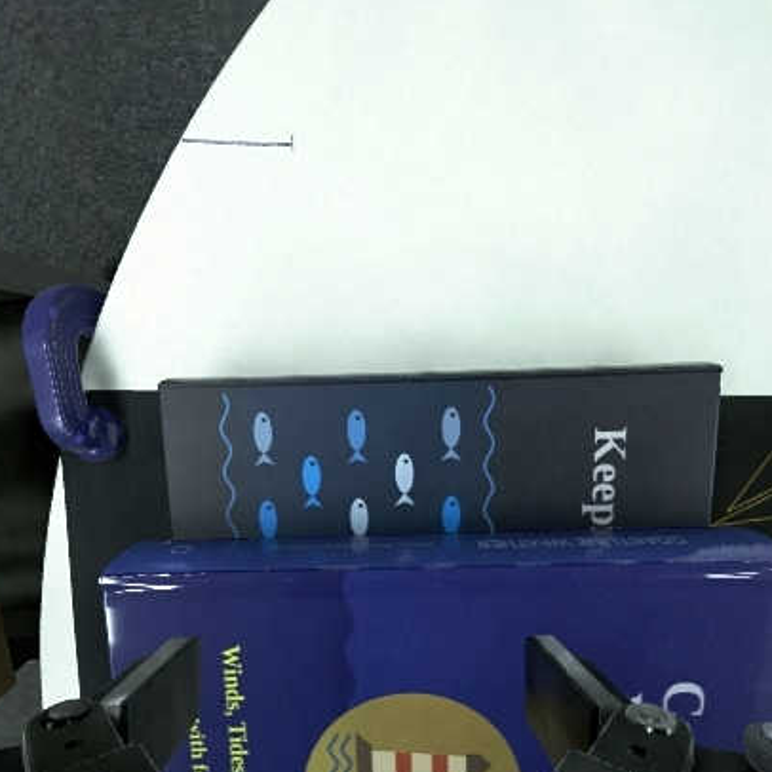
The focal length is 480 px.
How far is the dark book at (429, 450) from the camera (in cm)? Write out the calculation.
Actual span ~ 23.5 cm
Edge pixels: (165, 457), (716, 443)
Span in the image = sqrt((716 - 165)**2 + (457 - 443)**2) = 551 px
Depth = focal length * actual span / span in the image = 480 * 23.5 / 551 = 20.5 cm
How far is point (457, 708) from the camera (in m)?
0.18
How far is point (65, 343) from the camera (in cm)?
23.9
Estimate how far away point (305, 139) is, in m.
0.23
